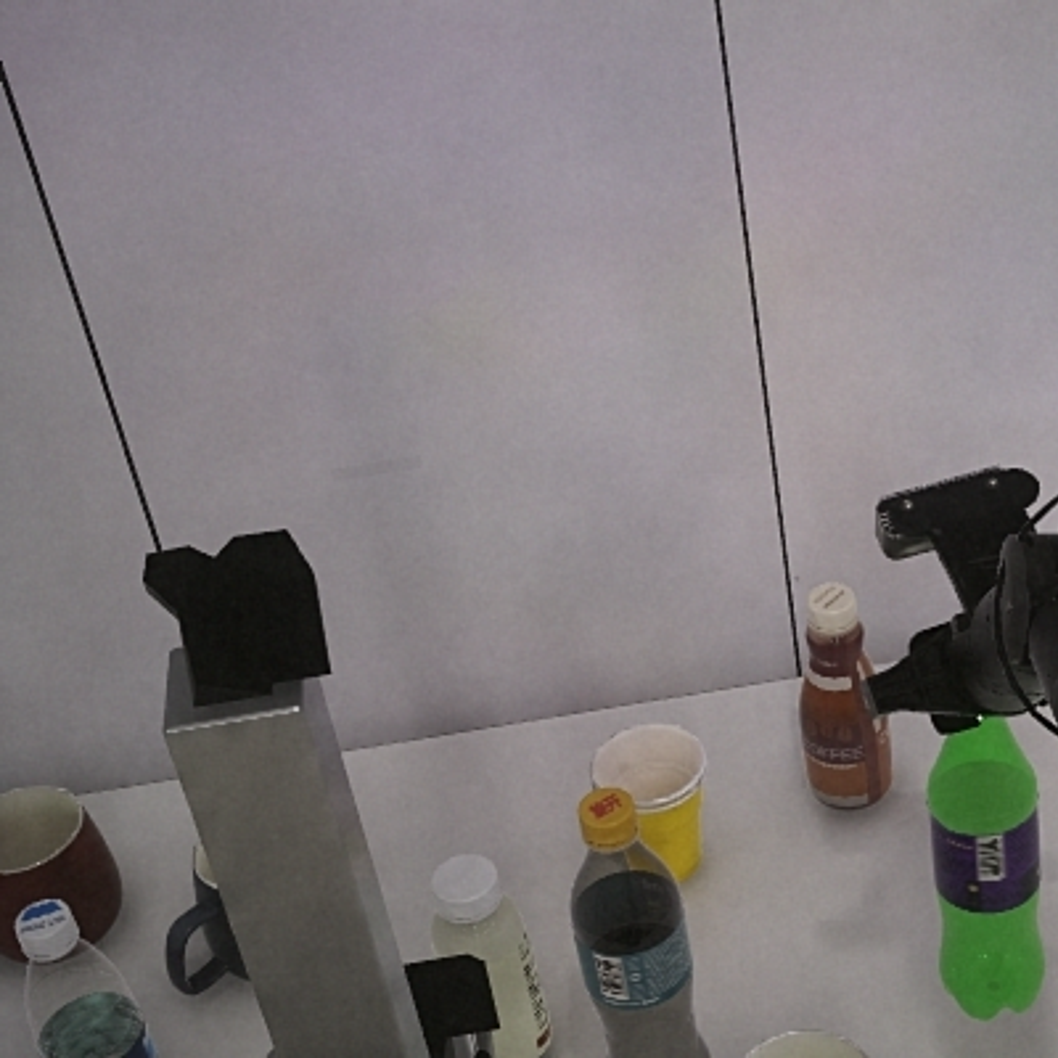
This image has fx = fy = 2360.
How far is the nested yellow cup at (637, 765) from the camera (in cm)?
152.6
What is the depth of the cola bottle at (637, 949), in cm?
129.5
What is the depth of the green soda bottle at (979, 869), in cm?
133.3
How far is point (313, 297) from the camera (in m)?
1.44
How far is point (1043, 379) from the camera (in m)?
1.55
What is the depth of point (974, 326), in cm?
152.4
